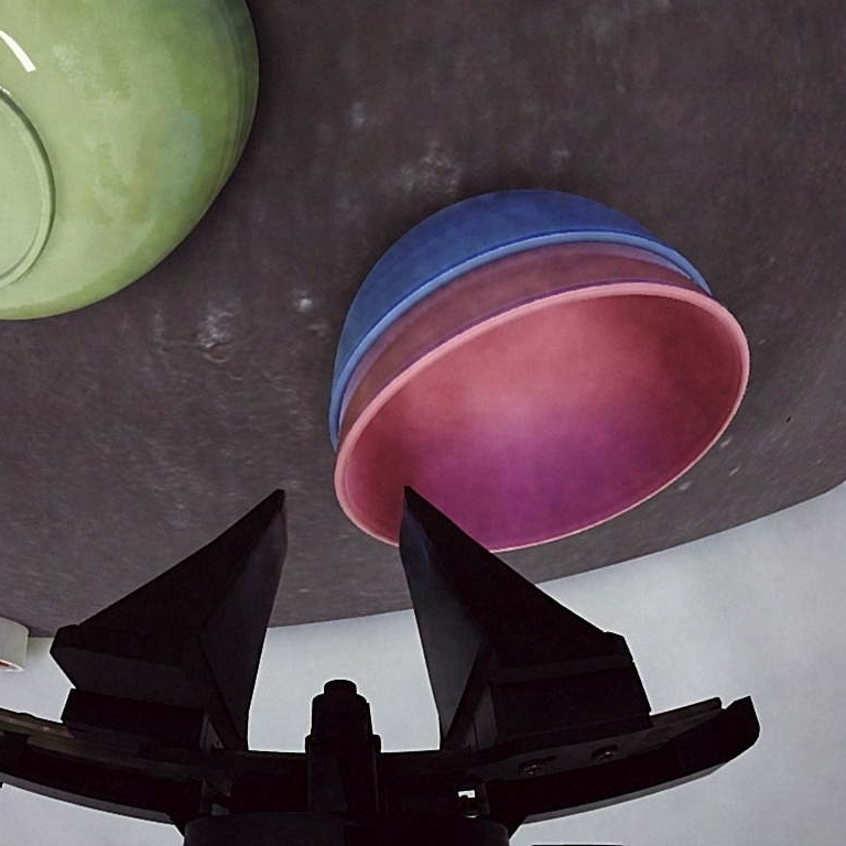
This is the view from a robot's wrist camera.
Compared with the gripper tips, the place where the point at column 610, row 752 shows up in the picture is lower.
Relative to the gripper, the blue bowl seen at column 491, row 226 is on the right.
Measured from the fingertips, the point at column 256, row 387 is 12 centimeters away.
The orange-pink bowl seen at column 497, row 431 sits 24 centimeters from the camera.
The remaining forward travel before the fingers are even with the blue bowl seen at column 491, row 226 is 2 centimeters.
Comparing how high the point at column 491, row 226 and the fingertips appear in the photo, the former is higher.
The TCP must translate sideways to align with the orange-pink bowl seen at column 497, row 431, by 7 centimeters right.
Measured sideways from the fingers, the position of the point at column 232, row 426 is 6 centimeters left.
